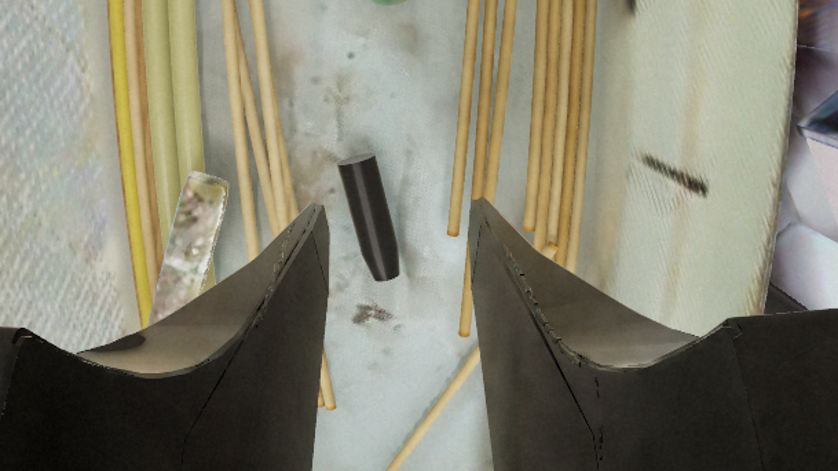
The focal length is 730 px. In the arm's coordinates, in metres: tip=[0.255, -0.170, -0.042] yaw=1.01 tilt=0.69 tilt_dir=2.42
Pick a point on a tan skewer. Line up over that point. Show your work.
Tan skewer: at (262, 153)
Going straight down, the gripper lands at: (372, 140)
Offset right in the picture ≈ -0.030 m
Offset up in the picture ≈ -0.001 m
Picture right, in the arm's axes = (cos(yaw), sin(yaw)) = (cos(1.01), sin(1.01)) = (0.532, 0.847)
Picture up, in the arm's axes = (-sin(yaw), cos(yaw)) = (-0.847, 0.532)
Move = offset right × picture right + offset up × picture up = -0.030 × (0.532, 0.847) + (-0.001) × (-0.847, 0.532) = (-0.015, -0.026) m
Target = tip + move = (0.255, -0.170) + (-0.015, -0.026) = (0.240, -0.196) m
Distance to move = √((-0.015)² + (-0.026)²) = 0.030 m
Lined up to begin with (within 0.02 m)? 0.030 ≥ 0.02, so no
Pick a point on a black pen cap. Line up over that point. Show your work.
Black pen cap: at (369, 200)
Going straight down, the gripper lands at: (372, 140)
Offset right in the picture ≈ -0.002 m
Offset up in the picture ≈ -0.013 m
Picture right, in the arm's axes = (cos(yaw), sin(yaw)) = (cos(1.01), sin(1.01)) = (0.532, 0.847)
Picture up, in the arm's axes = (-sin(yaw), cos(yaw)) = (-0.847, 0.532)
Move = offset right × picture right + offset up × picture up = -0.002 × (0.532, 0.847) + (-0.013) × (-0.847, 0.532) = (0.010, -0.009) m
Target = tip + move = (0.255, -0.170) + (0.010, -0.009) = (0.265, -0.179) m
Distance to move = √(0.010² + (-0.009)²) = 0.013 m
Lined up to begin with (within 0.02 m)? 0.013 < 0.02, so yes
